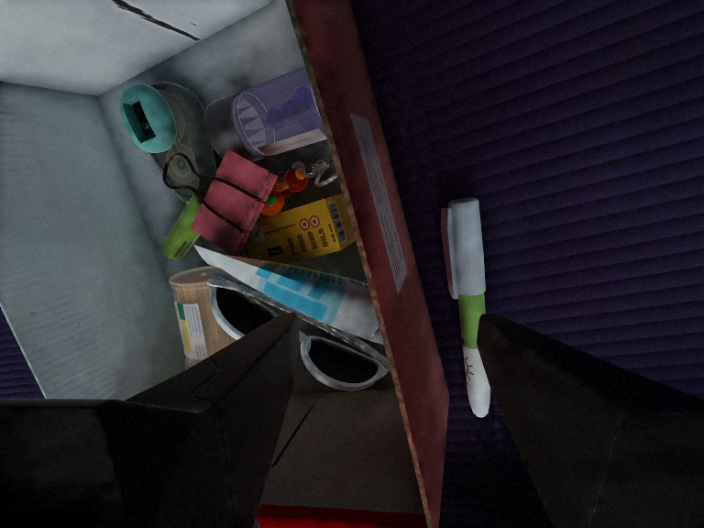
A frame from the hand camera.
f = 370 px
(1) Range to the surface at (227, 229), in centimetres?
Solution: Roughly 20.6 cm from the viewpoint.
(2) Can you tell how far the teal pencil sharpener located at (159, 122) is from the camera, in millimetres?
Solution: Looks like 222 mm.
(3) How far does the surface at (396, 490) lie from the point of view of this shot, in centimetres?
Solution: Around 17.3 cm.
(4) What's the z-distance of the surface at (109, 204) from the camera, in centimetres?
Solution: Close to 26.5 cm.
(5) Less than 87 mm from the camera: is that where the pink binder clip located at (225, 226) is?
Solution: no
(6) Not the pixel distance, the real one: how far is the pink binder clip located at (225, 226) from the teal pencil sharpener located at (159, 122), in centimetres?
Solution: About 7.9 cm.
